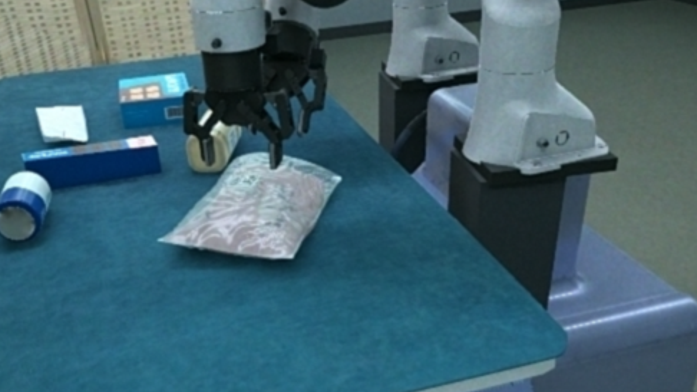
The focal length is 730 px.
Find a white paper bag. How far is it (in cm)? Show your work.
Location: (63, 118)
Endpoints: (39, 124), (85, 124)
Size in the image = 85 - 39 = 46 px
Physical size ~ 8.5 cm
Depth = focal length * physical size / size in the image = 730 * 8.5 / 46 = 134.9 cm
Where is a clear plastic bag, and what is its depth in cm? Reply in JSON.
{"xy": [283, 201], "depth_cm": 98.6}
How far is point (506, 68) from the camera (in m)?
1.06
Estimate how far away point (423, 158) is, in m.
1.63
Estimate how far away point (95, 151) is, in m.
1.17
